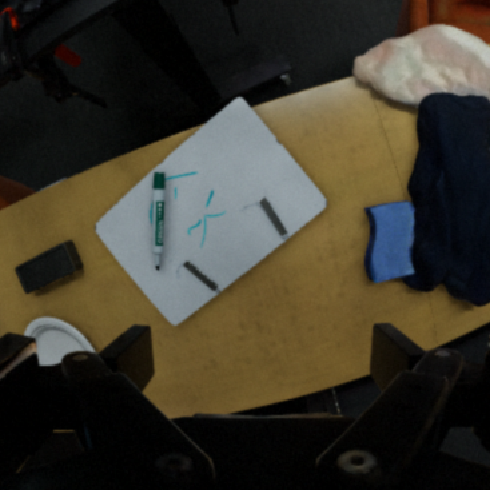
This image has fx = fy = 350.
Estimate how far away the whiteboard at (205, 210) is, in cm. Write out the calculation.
Actual size ~ 19.9 cm
Endpoints: (164, 160), (252, 266)
Apparent size = sqrt((252 - 164)**2 + (266 - 160)**2) = 138 px
Distance = focal length * actual size / apparent size = 350 * 19.9 / 138 = 50.5 cm
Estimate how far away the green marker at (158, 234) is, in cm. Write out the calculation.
Actual size ~ 11.9 cm
Endpoints: (158, 189), (158, 271)
Apparent size = 271 - 189 = 82 px
Distance = focal length * actual size / apparent size = 350 * 11.9 / 82 = 50.8 cm
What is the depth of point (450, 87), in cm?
44.2
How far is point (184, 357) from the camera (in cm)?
51.8
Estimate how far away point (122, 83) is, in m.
1.244
